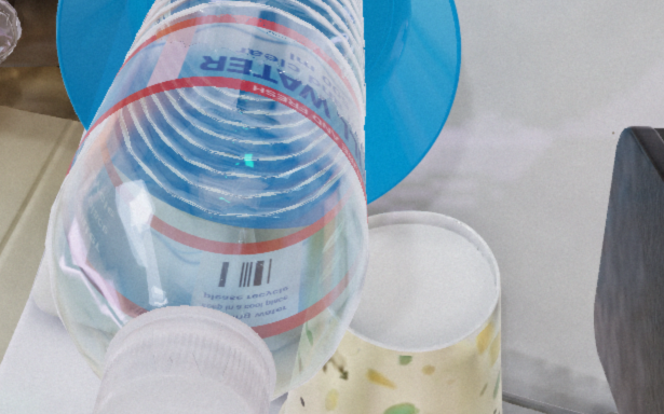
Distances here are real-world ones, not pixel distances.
The segment joining pixel x=606, y=370 and pixel x=592, y=217 has a length of 11.5 inches.
The camera sees the water bottle at x=194, y=125 at a depth of 6.7 inches.
Pixel x=599, y=273 is at a depth of 3.3 inches.
Between pixel x=547, y=271 and pixel x=606, y=370, the one that comes first in depth is pixel x=606, y=370.
Taking depth into account, pixel x=558, y=403 and the water bottle at x=194, y=125 are 11.5 inches apart.
Measured in 3D, the distance from pixel x=661, y=53 to pixel x=547, y=271 is 3.9 inches.
A straight line from pixel x=355, y=317 to pixel x=599, y=273 would be 8.6 inches long.
The camera sees pixel x=355, y=317 at a depth of 11.8 inches.
